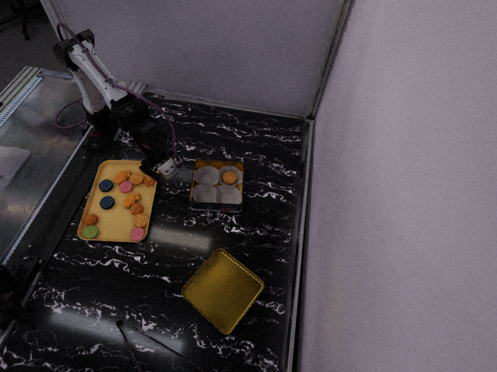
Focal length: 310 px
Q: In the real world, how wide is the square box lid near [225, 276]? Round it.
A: The true width of the square box lid near [225, 276] is 7 inches.
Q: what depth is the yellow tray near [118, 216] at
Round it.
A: The distance from the camera to the yellow tray near [118, 216] is 40 inches.
